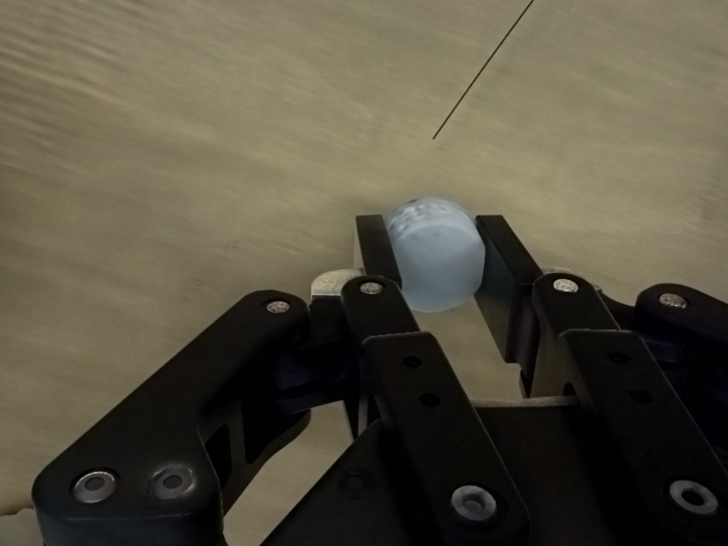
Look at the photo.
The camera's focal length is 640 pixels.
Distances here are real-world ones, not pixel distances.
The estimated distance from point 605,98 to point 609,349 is 11.5 centimeters.
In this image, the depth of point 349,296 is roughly 12.2 centimeters.
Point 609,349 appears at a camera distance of 10.2 centimeters.
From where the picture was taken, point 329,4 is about 17.1 centimeters away.
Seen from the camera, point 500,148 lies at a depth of 19.5 centimeters.
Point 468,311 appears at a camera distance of 22.1 centimeters.
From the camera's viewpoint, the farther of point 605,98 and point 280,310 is point 605,98.
